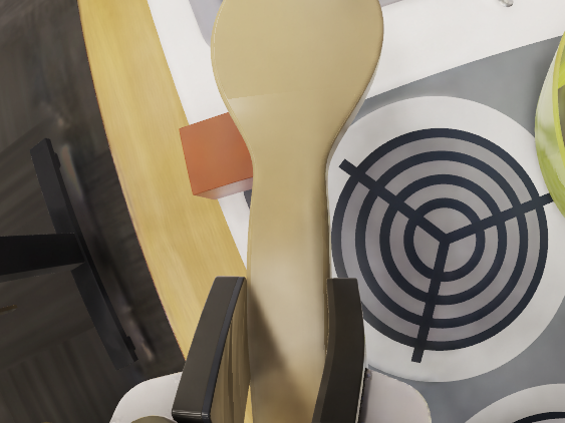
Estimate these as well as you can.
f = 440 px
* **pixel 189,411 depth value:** 0.063 meters
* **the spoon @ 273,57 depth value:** 0.098 meters
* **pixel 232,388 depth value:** 0.078 meters
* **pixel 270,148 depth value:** 0.095 meters
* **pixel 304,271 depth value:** 0.093 meters
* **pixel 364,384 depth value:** 0.068 meters
